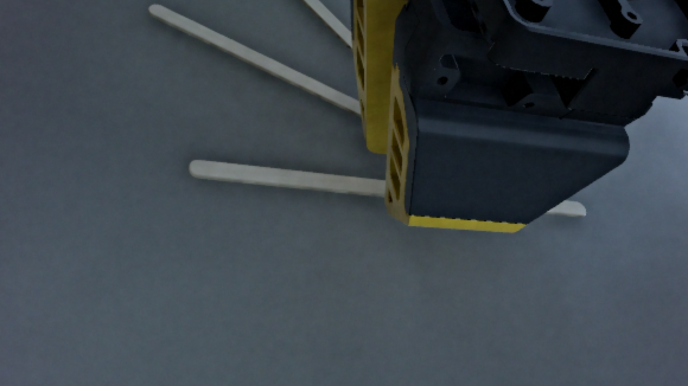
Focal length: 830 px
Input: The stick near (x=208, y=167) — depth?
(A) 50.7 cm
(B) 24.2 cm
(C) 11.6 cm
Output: B
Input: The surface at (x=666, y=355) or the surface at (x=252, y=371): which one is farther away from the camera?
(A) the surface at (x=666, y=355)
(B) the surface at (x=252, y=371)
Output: A
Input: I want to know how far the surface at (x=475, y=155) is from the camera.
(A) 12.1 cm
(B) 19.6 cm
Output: B
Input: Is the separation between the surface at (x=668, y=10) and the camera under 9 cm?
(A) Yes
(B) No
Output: B
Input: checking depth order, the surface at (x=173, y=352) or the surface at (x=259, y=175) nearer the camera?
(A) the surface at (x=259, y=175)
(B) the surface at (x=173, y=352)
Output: B
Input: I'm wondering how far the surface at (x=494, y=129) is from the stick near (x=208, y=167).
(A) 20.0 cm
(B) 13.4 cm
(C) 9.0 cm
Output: C
